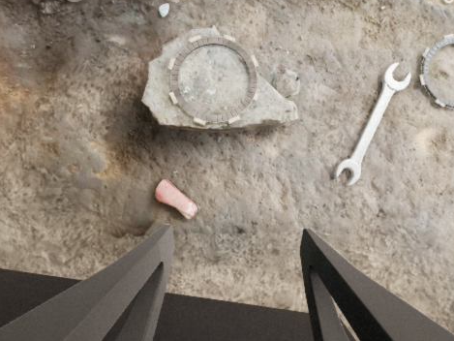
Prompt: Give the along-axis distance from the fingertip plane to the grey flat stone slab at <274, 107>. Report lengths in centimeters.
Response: Around 24.7 cm

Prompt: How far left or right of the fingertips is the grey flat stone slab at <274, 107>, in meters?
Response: Right: 0.043 m

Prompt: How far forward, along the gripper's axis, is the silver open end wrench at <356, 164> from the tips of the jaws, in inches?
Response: Around 9.8 in

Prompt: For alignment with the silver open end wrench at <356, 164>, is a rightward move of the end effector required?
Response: Yep

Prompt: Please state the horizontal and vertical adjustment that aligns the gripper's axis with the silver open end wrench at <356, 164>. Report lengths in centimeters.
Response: Right: 17.4 cm, down: 9.6 cm

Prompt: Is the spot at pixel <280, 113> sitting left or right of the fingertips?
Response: Right

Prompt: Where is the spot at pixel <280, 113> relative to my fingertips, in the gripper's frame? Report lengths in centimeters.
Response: Right: 5.1 cm, down: 1.6 cm, forward: 24.5 cm

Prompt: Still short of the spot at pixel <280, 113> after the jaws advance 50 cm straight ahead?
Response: Nope

